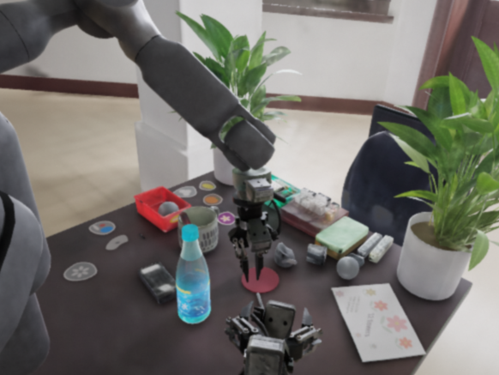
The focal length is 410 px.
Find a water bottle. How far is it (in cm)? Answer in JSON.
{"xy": [199, 287], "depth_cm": 81.9}
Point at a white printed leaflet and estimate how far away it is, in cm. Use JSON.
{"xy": [380, 326], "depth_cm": 90.7}
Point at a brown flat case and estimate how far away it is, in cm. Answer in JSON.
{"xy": [293, 213], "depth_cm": 119.7}
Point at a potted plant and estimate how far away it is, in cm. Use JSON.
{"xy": [447, 241], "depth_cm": 94.6}
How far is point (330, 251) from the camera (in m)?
1.099
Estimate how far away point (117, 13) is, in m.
0.684
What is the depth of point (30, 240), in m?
0.320
